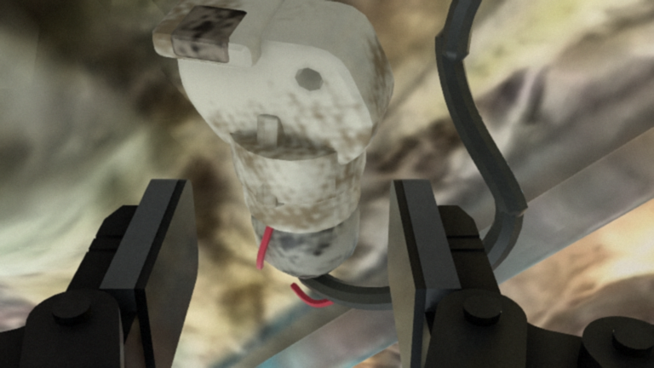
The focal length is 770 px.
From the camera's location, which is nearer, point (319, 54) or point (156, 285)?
point (156, 285)

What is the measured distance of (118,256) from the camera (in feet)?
0.38

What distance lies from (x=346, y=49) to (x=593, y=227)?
0.08 m

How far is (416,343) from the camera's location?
114 millimetres

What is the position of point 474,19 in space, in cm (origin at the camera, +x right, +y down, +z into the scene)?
(3.0, -3.4, 15.7)

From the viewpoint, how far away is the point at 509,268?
0.649 ft

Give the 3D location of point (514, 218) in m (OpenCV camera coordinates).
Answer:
(0.037, 0.007, 0.152)

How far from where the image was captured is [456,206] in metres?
0.14

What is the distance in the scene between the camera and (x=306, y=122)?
16.2cm

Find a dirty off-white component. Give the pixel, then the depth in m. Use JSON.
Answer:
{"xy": [326, 71], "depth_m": 0.151}

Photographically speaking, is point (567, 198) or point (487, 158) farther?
point (567, 198)

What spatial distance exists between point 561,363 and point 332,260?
9.4cm

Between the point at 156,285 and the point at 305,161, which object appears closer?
the point at 156,285

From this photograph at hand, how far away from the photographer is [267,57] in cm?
15.3

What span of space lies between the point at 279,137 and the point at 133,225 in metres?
0.05

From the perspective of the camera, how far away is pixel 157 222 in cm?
12.6

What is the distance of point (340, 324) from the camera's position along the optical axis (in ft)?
0.75

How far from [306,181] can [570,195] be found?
2.63 inches
